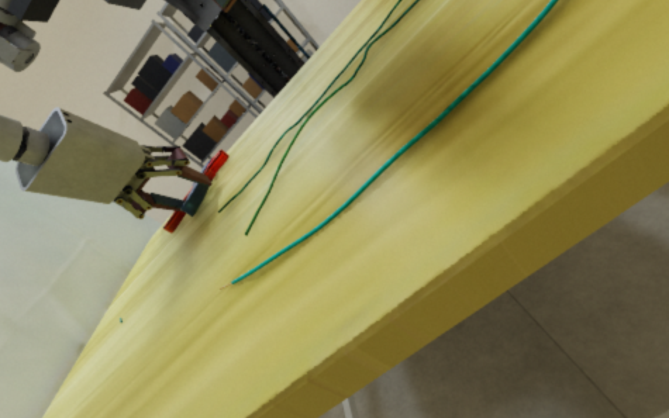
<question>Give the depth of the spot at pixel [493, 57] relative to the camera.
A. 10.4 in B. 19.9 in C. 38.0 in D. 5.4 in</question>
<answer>D.</answer>
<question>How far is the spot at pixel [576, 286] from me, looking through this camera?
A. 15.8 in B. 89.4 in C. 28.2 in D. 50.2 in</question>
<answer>C.</answer>
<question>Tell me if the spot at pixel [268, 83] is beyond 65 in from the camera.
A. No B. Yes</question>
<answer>A.</answer>
